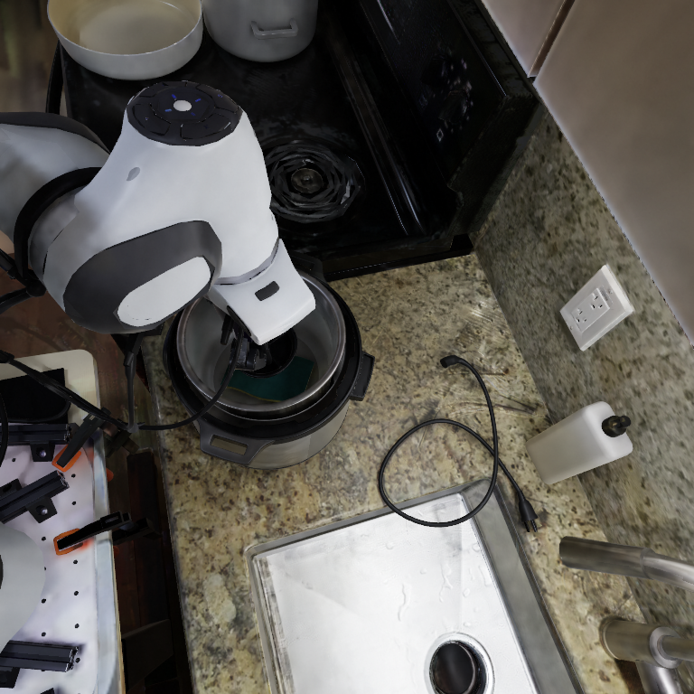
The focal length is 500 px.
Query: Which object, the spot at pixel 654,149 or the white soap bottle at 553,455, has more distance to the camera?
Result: The white soap bottle at 553,455
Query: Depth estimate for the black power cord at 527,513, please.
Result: 73.5 cm
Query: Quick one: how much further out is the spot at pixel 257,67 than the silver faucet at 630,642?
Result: 38.4 cm
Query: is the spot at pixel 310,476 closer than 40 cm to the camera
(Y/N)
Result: N
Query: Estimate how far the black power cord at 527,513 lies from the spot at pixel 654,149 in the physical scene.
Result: 63.5 cm
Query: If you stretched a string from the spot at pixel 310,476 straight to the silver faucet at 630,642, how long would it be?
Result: 46.3 cm
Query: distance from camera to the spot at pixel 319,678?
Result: 76.4 cm
